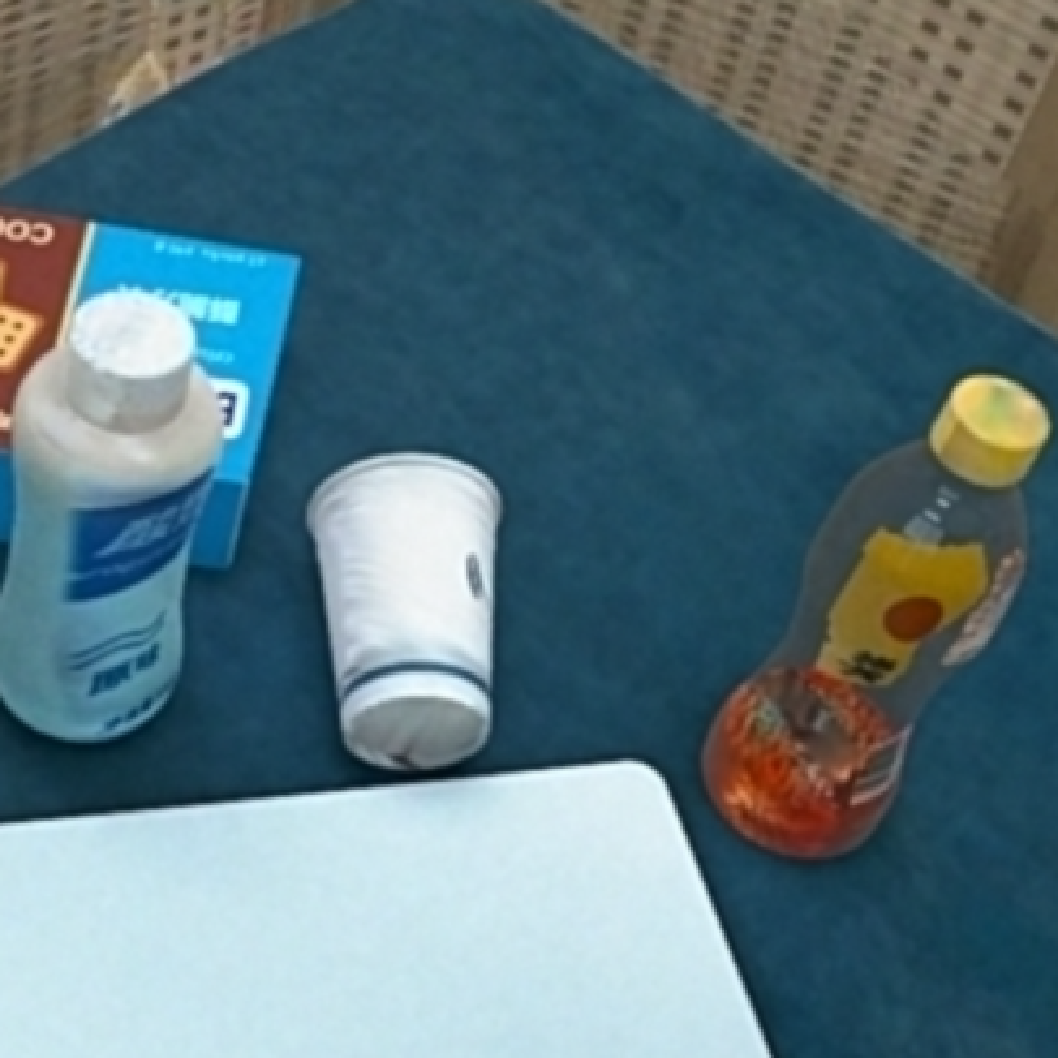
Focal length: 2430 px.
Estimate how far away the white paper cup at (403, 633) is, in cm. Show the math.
Actual size ≈ 11.4 cm
Edges: (403, 453), (403, 768)
Apparent size = 768 - 453 = 315 px
Depth = focal length · actual size / apparent size = 2430 · 11.4 / 315 = 87.9 cm
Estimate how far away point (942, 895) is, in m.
0.89
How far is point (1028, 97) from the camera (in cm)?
137.6
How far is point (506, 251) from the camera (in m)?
1.09
